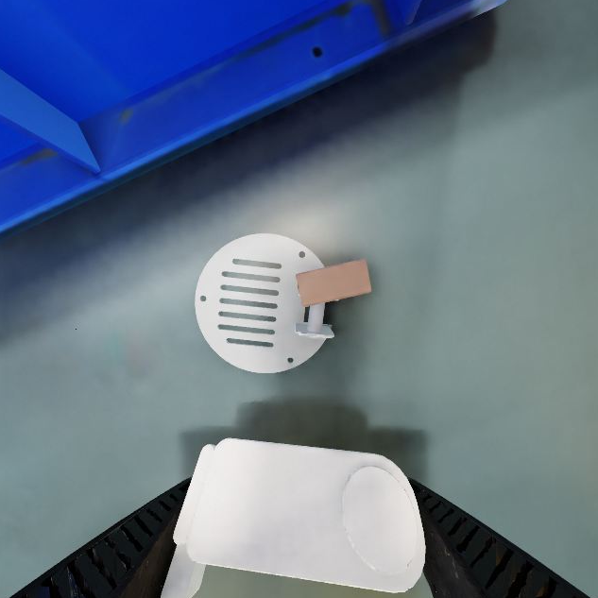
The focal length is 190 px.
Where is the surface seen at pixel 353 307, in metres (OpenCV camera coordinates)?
(0.030, 0.004, 0.103)

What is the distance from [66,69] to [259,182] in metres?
0.070

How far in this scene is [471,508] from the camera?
112 millimetres

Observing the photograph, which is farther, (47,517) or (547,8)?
(47,517)

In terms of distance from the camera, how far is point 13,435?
0.360 feet

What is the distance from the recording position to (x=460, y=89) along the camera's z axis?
0.094m

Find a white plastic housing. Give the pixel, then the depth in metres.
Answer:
(328, 541), 0.054 metres

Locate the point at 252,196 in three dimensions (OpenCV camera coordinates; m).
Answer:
(-0.023, -0.053, 0.099)

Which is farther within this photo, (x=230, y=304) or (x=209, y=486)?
(x=230, y=304)

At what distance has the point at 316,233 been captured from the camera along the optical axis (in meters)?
0.100

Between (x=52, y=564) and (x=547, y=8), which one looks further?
(x=52, y=564)

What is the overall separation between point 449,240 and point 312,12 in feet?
0.375

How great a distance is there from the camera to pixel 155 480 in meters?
0.112

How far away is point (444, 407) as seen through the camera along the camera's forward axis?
0.107 metres

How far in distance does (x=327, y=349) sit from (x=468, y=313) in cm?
7.8

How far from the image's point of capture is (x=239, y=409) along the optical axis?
4.25 inches

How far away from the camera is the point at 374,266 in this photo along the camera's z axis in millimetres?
101

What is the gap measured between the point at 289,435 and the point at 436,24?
0.673 feet
